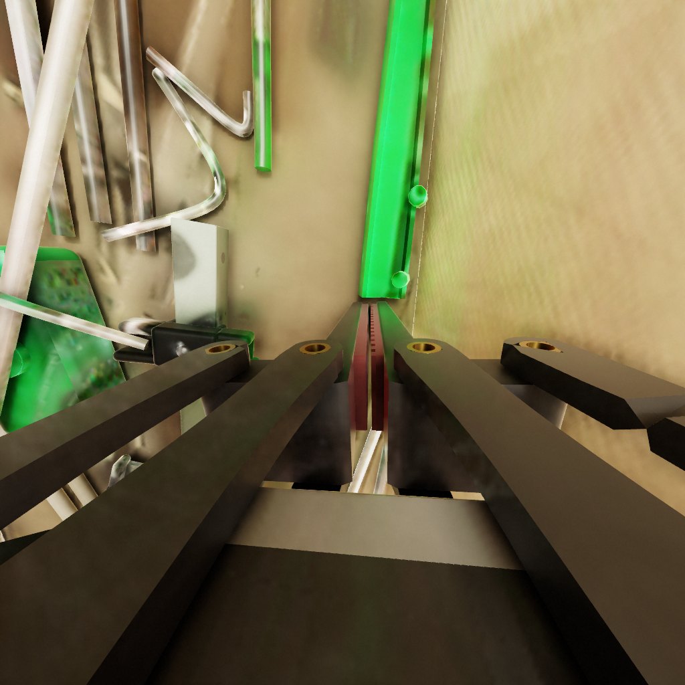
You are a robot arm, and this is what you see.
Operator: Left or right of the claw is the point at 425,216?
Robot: Right.
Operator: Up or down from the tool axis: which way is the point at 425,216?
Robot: Up.
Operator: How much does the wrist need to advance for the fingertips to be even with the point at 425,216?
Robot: 1.3 cm.
